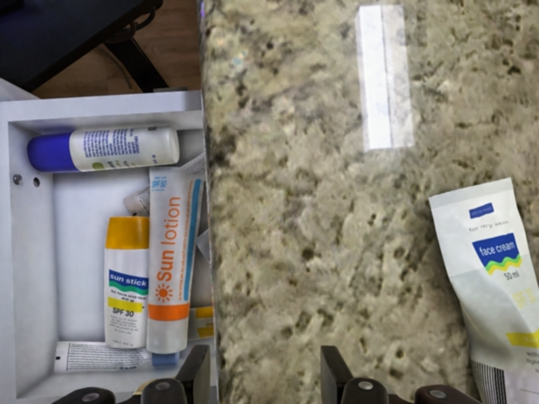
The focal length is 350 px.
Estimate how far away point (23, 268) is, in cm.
28.4
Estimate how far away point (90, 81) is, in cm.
104.5
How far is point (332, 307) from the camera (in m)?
0.202
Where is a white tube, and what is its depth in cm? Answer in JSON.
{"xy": [170, 266], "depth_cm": 29.5}
